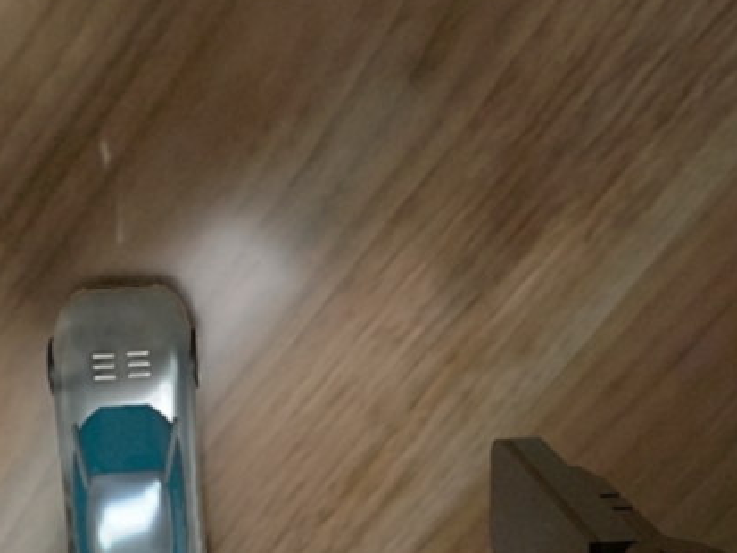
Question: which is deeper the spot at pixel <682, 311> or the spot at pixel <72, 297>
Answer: The spot at pixel <682, 311> is more distant.

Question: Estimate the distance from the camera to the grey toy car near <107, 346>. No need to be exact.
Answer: Looks like 19 cm.

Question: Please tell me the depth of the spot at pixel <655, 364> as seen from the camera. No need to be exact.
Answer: Roughly 23 cm from the viewpoint.

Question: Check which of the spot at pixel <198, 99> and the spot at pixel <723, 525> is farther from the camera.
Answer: The spot at pixel <723, 525> is deeper.

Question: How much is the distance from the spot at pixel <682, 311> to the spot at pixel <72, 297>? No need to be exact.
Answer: 14 cm

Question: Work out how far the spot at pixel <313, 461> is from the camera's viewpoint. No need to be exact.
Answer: Around 22 cm.

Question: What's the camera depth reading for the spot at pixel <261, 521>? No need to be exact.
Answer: It's about 22 cm away.

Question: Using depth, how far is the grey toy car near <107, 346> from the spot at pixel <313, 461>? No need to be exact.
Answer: About 6 cm apart.

